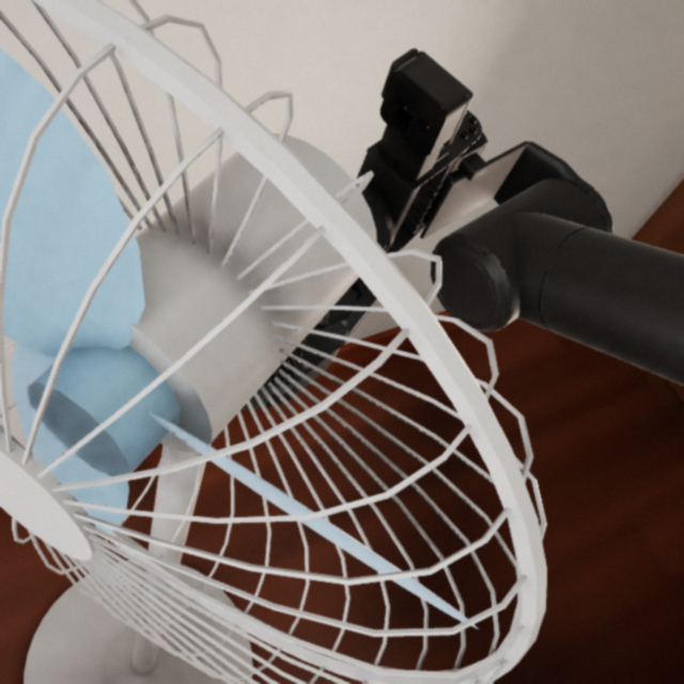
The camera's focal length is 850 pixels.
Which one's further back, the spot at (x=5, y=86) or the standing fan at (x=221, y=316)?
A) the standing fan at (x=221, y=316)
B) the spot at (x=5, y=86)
A
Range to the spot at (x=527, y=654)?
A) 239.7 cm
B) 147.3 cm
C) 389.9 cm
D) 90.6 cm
B
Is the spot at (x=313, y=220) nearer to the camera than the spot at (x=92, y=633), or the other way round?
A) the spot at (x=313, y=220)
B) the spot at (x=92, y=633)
A
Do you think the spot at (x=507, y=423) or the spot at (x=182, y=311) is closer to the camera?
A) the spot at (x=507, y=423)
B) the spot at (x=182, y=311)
B
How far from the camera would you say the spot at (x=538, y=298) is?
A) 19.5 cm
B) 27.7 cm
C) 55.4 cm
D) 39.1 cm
C
